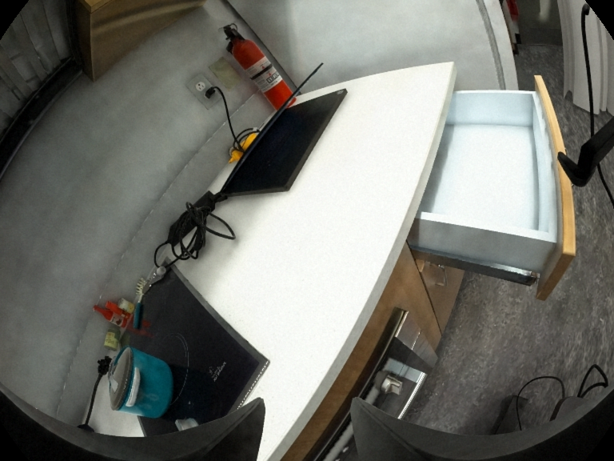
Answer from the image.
How far should I advance the hand so its fingertips are level with the spot at pixel (304, 350)? 13.1 cm.
How far should I advance the hand so its fingertips are level with the grey pot lid @ (119, 372)? 11.3 cm.
How far should I advance the hand so its fingertips are level with the spot at pixel (352, 202)? 27.0 cm.
